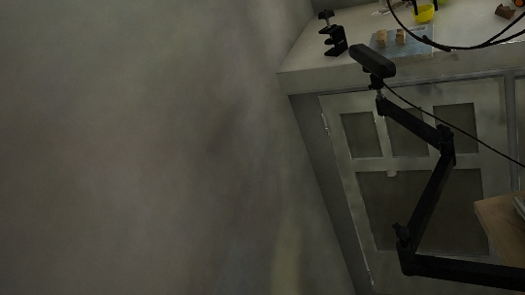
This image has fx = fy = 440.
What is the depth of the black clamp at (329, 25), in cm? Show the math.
Physical size ≈ 12.7 cm
Opposite edges: (325, 8), (337, 56)
Size in pixels = √((337 − 325)² + (56 − 8)²) = 49 px
Depth = focal length × physical size ÷ size in pixels = 440 × 12.7 ÷ 49 = 114.0 cm
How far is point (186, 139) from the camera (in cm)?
81.6
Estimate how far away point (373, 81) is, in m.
0.933
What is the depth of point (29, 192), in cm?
52.5
